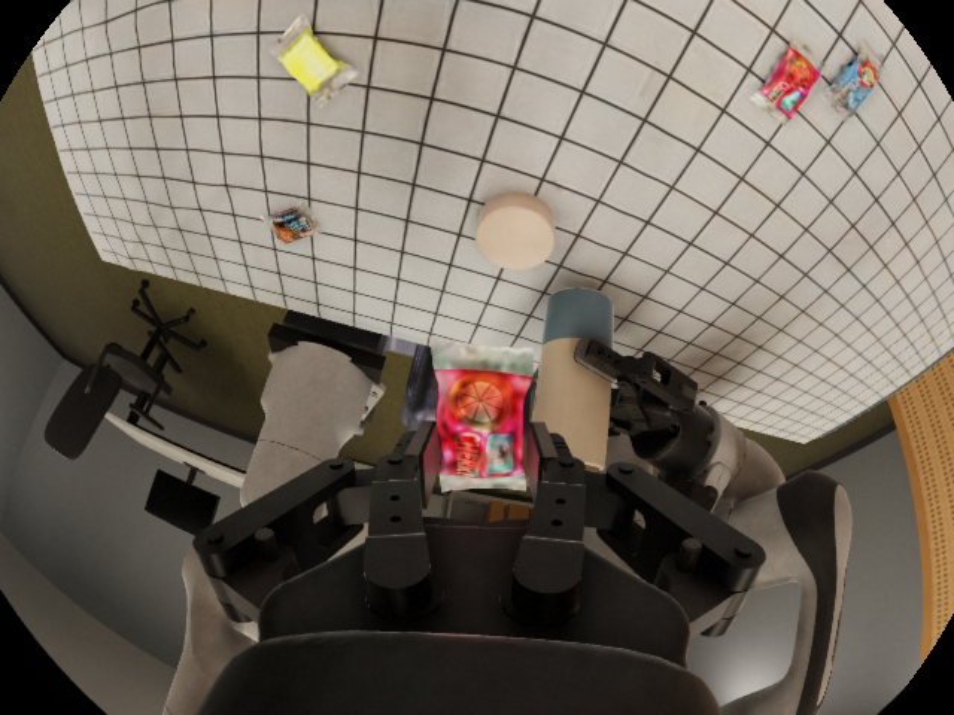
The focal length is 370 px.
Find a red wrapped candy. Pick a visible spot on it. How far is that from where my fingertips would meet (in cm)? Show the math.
Where the fingertips would meet: pixel (482, 447), depth ≈ 15.3 cm
Red wrapped candy: pixel (479, 401), depth ≈ 14.9 cm
Ahead = object depth - fingertip depth = 14.9 - 15.3 = -0.4 cm
Right of the fingertips ≈ -0.2 cm
Down from the fingertips ≈ -2.0 cm
Total distance = sqrt(ahead^2 + right^2 + down^2) = sqrt((-0.4)^2 + (-0.2)^2 + (-2.0)^2) = 2.0 cm
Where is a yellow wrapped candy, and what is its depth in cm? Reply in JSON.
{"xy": [288, 49], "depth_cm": 17.4}
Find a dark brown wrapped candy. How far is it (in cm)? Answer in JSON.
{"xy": [295, 218], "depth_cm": 30.5}
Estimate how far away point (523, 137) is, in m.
0.23
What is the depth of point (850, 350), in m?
0.33
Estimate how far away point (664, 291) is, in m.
0.33
